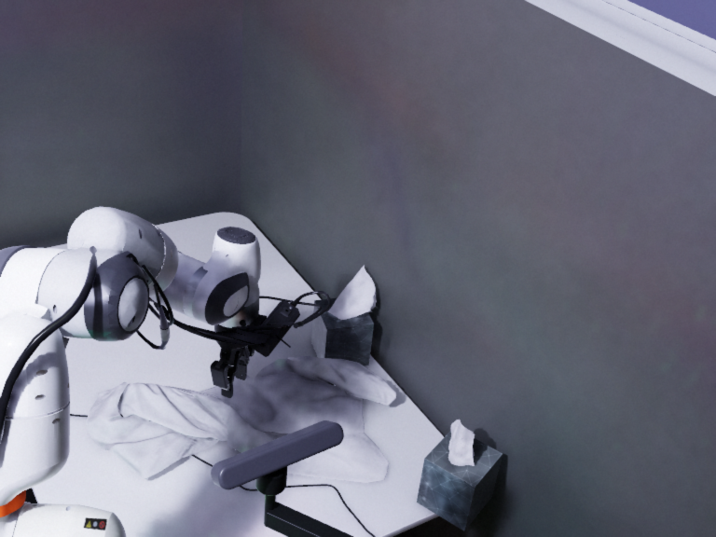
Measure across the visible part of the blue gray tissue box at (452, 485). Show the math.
Physical span ≈ 16.2 cm
Edge pixels: (436, 513), (480, 441)
Apparent span = √((480 - 436)² + (513 - 441)²) = 84 px
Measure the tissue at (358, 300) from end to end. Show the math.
Physical span ≈ 10.9 cm
Edge pixels: (343, 319), (373, 282)
Apparent span = √((373 - 343)² + (319 - 282)²) = 48 px
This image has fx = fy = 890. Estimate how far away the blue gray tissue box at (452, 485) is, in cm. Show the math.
Depth = focal length · physical span / apparent span = 890 · 16.2 / 84 = 171.6 cm
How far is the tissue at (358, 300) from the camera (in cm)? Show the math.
Depth = focal length · physical span / apparent span = 890 · 10.9 / 48 = 202.1 cm
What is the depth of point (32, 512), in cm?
111.2
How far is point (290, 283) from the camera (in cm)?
231.0
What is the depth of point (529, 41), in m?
1.412
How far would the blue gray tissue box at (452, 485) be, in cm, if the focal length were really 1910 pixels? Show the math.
Depth = focal length · physical span / apparent span = 1910 · 16.2 / 84 = 368.4 cm
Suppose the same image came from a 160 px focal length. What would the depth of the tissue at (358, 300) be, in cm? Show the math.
Depth = focal length · physical span / apparent span = 160 · 10.9 / 48 = 36.3 cm
